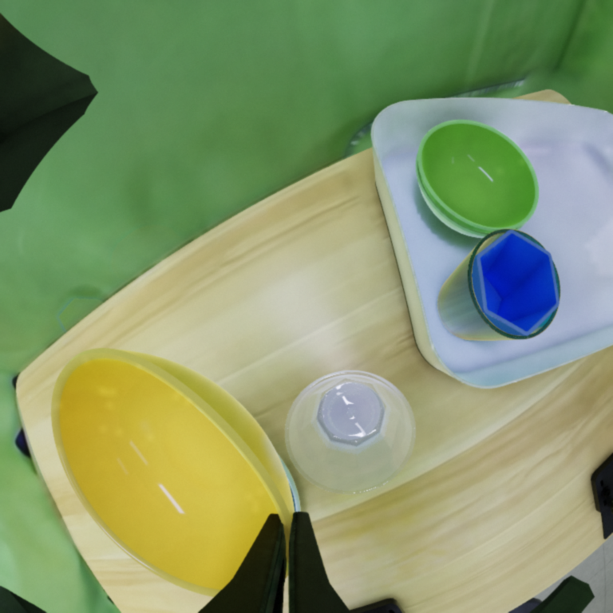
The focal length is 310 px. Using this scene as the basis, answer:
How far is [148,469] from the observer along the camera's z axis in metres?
0.13

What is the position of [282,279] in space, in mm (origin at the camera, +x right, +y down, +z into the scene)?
(-23, -26, 300)

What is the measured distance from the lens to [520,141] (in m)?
0.28

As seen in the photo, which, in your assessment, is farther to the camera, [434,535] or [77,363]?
[434,535]

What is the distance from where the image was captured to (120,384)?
0.388 ft

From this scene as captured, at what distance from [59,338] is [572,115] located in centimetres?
73.0

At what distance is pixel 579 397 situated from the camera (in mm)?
231

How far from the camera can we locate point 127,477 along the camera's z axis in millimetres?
126

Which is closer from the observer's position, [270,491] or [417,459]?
[270,491]

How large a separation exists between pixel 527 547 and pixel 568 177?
448 millimetres

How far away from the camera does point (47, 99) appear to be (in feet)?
0.03

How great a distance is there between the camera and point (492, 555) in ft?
0.71

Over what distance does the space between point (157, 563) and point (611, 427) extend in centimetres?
44.8

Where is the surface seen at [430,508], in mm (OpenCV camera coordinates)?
(122, 198, 242)

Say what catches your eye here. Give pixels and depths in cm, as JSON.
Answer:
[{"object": "green cup", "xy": [465, 316], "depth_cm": 19.4}, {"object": "yellow bowl", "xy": [193, 527], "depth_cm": 12.2}, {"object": "clear cup", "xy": [326, 440], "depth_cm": 24.6}, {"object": "green bowl", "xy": [456, 172], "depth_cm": 26.5}]

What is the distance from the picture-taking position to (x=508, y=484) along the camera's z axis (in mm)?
231

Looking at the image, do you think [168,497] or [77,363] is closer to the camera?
[77,363]

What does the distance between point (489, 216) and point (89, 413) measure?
0.34 meters
